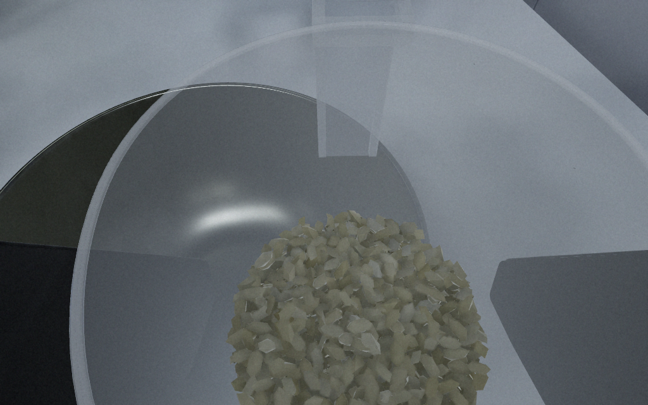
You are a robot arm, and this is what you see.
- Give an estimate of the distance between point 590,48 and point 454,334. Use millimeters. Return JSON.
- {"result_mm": 505}
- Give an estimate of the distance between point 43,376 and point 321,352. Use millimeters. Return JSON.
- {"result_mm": 56}
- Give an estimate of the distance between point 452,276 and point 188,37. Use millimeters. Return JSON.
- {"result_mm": 412}
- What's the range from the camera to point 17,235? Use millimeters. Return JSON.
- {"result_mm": 206}
